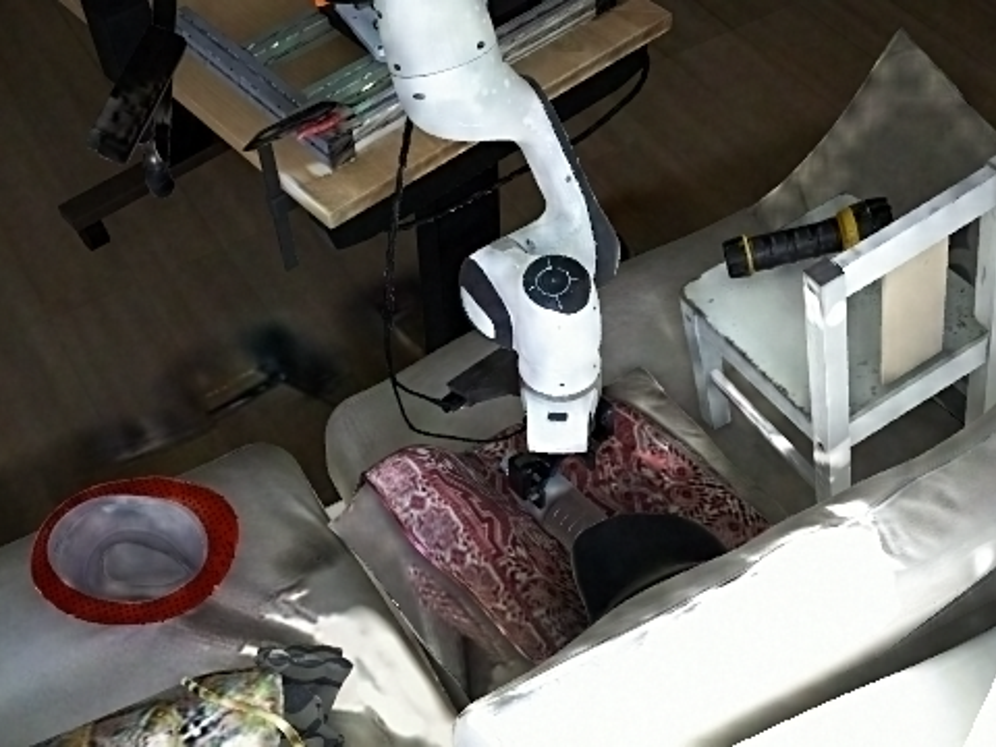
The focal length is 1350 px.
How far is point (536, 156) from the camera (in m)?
1.407
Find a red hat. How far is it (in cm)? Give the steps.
Pixel: (123, 542)
Endpoints: (31, 549), (236, 549)
Size in the image = 236 - 31 = 205 px
True size: about 25.8 cm
Depth = focal length * true size / size in the image = 1350 * 25.8 / 205 = 169.9 cm
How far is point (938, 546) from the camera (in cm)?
129.7
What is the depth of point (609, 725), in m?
1.174
